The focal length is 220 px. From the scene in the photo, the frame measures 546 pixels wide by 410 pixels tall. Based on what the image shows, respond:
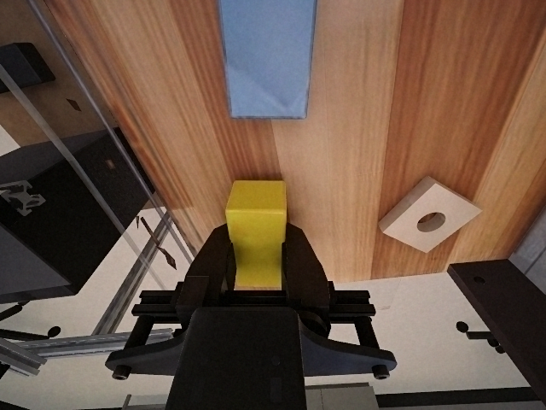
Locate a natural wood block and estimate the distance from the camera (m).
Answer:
[444,225], 0.145 m

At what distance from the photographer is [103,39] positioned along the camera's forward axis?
0.095m

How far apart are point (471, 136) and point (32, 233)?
0.456 m

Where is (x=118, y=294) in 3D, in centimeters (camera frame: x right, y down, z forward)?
(-25.8, 14.9, 37.5)

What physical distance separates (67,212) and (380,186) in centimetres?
42.6

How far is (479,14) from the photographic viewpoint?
9.0 centimetres

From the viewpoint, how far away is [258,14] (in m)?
0.067

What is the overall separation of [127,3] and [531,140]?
0.204 meters

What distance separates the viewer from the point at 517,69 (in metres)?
0.102

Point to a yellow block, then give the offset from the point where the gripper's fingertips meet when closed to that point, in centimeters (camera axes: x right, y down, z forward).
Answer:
(258,207), offset (0.1, -1.8, -2.8)

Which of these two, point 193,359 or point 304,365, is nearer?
point 193,359

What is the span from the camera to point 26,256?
0.143 meters

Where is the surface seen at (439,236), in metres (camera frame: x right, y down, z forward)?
(0.112, 0.021, 0.151)

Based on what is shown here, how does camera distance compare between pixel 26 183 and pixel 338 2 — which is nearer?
pixel 338 2

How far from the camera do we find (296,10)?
66 mm

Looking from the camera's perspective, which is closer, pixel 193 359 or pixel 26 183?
pixel 193 359

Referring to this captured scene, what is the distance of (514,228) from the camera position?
160 millimetres

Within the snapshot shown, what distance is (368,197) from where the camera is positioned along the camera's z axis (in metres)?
0.145

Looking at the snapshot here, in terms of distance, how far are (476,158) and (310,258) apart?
0.113m
